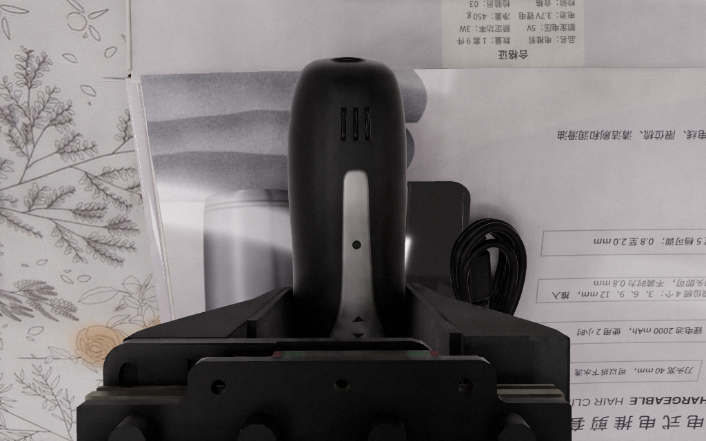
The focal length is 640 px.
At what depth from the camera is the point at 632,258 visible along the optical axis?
0.249 metres

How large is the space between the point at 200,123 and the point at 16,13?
113 millimetres

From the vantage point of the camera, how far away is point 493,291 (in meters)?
0.249

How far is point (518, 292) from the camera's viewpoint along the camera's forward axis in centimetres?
23.7

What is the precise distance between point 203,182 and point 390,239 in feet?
0.317

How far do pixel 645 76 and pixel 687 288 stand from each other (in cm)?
8.8

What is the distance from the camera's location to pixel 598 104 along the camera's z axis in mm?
226

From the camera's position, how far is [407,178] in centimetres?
23.6

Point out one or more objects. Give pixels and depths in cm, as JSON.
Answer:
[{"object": "black coiled charging cord", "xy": [475, 290], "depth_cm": 23.8}, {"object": "black hair clipper", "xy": [329, 176], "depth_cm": 16.0}]

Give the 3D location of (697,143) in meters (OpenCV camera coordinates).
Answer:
(0.124, -0.028, 0.232)

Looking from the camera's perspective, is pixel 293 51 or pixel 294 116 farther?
pixel 293 51

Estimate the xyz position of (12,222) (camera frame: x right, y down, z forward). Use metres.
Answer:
(-0.164, 0.001, 0.310)

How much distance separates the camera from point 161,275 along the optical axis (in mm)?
253

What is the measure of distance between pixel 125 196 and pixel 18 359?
0.114 m

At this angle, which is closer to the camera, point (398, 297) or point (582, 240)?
point (398, 297)

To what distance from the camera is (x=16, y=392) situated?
347 mm

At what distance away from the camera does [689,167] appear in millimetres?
235
